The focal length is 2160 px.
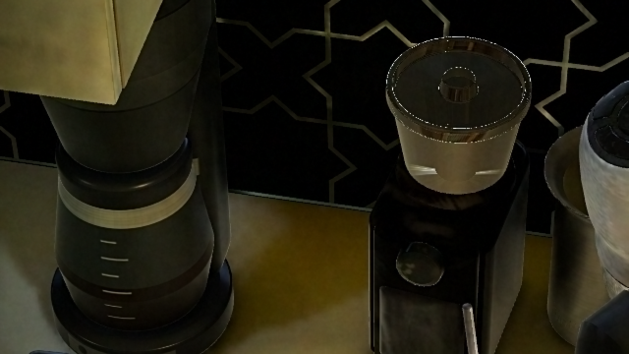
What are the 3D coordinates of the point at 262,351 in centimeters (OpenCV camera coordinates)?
(-4.7, 15.8, 196.0)

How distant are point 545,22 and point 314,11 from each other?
8.21 inches

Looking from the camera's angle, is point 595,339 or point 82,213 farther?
point 82,213

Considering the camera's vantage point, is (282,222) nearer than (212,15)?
No

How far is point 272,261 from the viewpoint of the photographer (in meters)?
2.042

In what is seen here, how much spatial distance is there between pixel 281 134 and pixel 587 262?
33.7 cm

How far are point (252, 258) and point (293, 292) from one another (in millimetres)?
60

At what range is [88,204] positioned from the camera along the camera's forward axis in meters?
1.831

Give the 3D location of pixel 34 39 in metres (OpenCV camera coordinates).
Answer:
(-0.197, -0.097, 1.522)

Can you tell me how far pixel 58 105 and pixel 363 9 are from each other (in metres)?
0.312

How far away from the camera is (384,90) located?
77.76 inches

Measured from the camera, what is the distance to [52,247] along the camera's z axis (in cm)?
206.2

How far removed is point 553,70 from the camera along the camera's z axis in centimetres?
191.4

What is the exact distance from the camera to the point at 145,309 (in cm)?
189.7

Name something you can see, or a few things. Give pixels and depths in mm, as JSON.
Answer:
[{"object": "coffee grinder", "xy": [451, 180], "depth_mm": 1820}]

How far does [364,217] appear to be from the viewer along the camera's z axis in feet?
6.828

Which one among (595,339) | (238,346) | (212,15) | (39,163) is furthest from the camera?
(39,163)

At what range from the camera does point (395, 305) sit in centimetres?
187.7
